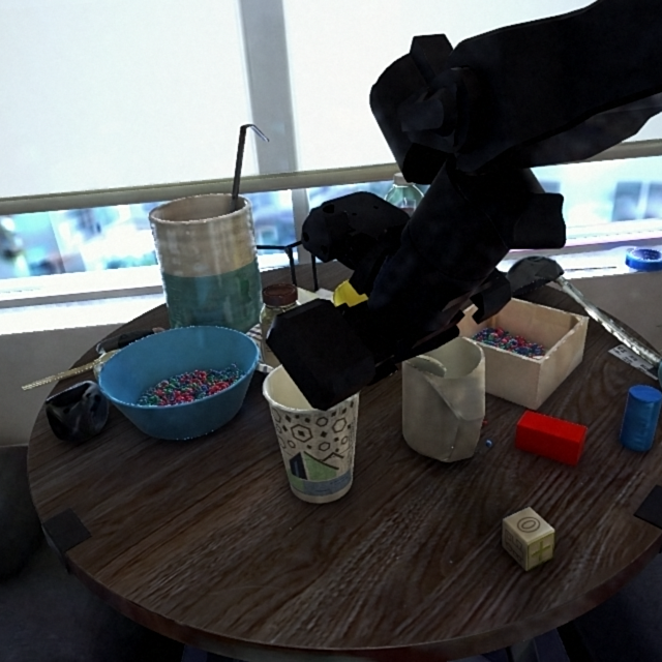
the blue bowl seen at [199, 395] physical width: 164 mm.
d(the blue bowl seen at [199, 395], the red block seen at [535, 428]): 367 mm.
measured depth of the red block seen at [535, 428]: 583 mm.
